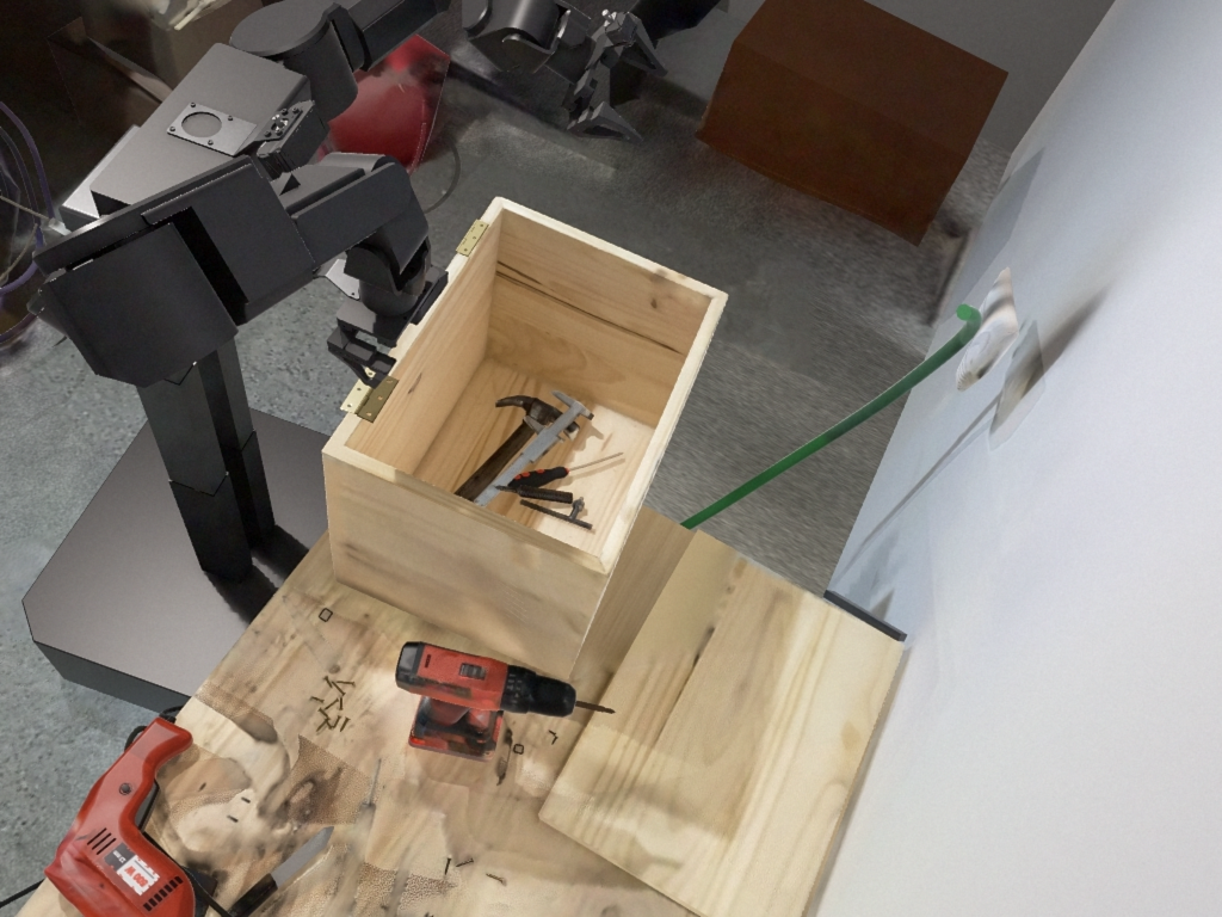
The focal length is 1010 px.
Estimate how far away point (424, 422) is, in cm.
139.8
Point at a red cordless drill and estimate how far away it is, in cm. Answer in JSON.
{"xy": [464, 711], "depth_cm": 116.2}
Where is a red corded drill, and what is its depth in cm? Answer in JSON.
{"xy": [106, 829], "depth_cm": 111.1}
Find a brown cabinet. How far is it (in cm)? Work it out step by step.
Location: (851, 78)
Endpoints: (731, 46), (965, 163)
Apparent size = sqrt((965 - 731)^2 + (163 - 46)^2) = 262 px
Actual size: about 60.5 cm
Distance = focal length * actual size / apparent size = 1010 * 60.5 / 262 = 233.2 cm
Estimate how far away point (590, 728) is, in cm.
130.4
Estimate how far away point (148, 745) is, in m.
1.175
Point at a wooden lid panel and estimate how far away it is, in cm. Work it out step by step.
Location: (728, 705)
Endpoints: (655, 889), (818, 597)
Apparent size = sqrt((818 - 655)^2 + (889 - 597)^2) = 334 px
Actual size: about 47.0 cm
Distance = focal length * actual size / apparent size = 1010 * 47.0 / 334 = 142.1 cm
